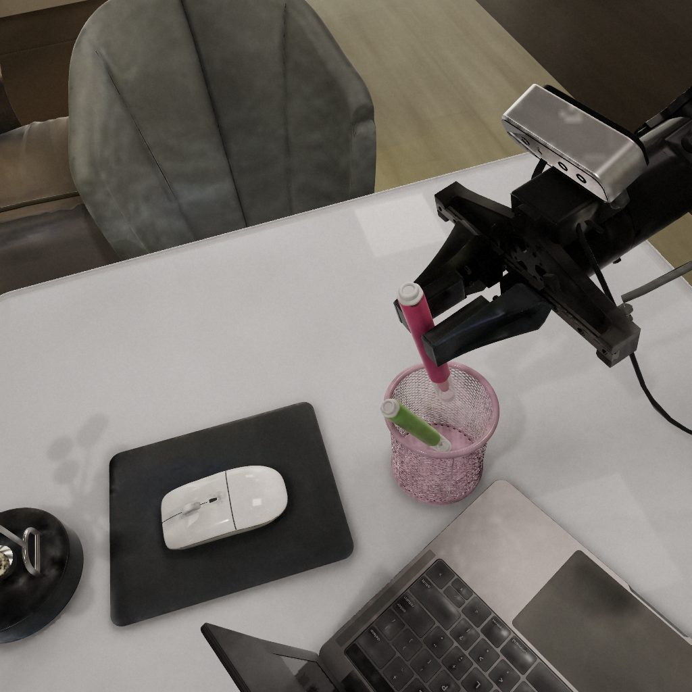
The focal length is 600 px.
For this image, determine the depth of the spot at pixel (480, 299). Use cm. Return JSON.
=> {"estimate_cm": 34.8}
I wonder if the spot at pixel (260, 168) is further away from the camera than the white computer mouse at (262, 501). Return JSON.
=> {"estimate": true}
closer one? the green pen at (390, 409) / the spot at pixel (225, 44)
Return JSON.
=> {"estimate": "green pen at (390, 409)"}
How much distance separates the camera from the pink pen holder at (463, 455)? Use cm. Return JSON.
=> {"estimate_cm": 43.7}
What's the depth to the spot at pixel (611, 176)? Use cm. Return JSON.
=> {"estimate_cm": 27.8}
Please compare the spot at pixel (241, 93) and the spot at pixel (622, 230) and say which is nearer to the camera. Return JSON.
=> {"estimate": "spot at pixel (622, 230)"}
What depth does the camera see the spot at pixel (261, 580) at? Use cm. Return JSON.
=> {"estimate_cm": 48.5}
